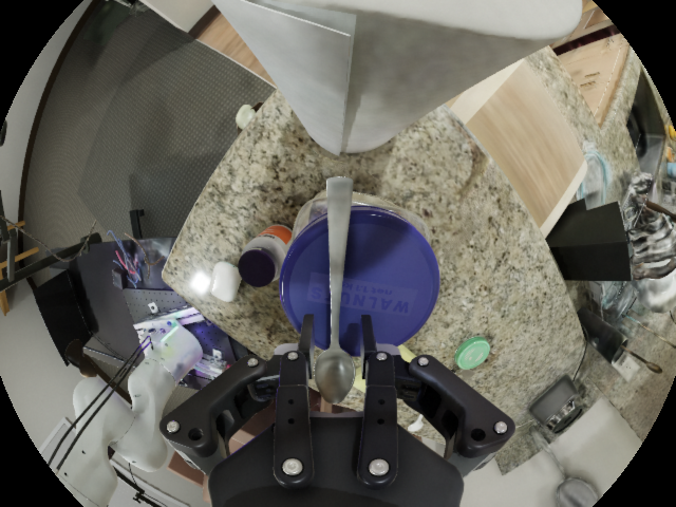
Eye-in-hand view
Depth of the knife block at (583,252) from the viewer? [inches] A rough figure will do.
13 in

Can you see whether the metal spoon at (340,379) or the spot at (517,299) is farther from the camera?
The spot at (517,299)

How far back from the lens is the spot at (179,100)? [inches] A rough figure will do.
42 in

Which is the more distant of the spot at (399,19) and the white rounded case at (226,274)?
The white rounded case at (226,274)

